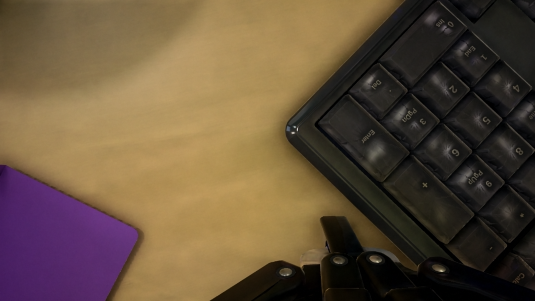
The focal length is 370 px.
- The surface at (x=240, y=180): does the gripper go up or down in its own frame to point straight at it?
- up
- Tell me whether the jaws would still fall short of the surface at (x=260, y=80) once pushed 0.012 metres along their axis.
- yep
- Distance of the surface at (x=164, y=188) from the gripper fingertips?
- 0.080 metres
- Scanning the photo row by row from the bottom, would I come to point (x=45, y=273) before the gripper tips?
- yep
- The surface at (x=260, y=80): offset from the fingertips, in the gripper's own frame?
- left by 0.032 metres; up by 0.068 metres; forward by 0.022 metres
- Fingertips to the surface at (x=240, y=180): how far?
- 0.049 metres
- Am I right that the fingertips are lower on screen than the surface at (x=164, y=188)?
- yep
